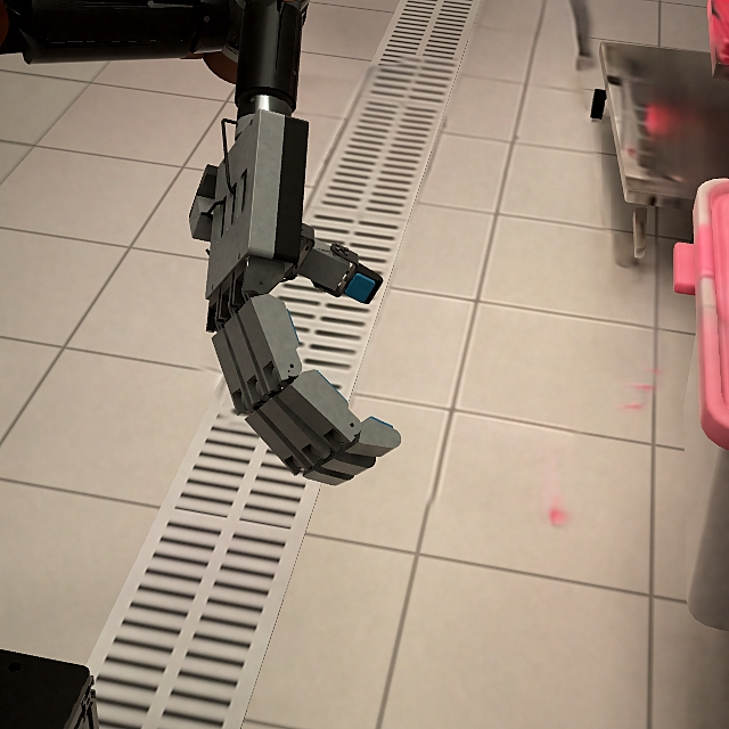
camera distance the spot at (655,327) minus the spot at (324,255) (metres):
1.09
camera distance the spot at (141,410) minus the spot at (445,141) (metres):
-0.74
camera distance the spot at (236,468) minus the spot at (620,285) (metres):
-0.43
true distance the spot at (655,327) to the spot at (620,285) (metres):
0.13
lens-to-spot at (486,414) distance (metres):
1.88
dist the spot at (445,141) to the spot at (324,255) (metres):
1.64
